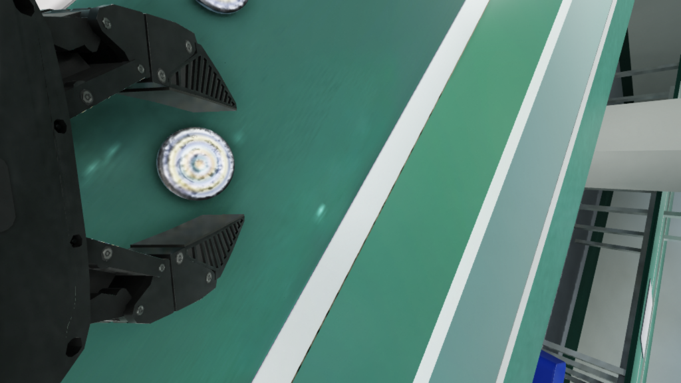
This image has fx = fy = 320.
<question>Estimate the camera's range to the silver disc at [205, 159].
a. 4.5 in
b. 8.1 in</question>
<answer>b</answer>
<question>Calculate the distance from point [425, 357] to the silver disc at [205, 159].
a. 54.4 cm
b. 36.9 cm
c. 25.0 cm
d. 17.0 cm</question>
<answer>b</answer>
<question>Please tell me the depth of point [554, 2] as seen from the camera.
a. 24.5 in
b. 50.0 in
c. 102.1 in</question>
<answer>a</answer>
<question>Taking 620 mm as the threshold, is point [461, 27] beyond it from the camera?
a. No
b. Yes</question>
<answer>a</answer>
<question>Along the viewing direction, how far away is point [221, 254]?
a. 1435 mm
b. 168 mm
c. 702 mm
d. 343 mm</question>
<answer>b</answer>
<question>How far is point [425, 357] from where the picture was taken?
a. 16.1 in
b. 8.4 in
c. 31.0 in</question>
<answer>a</answer>
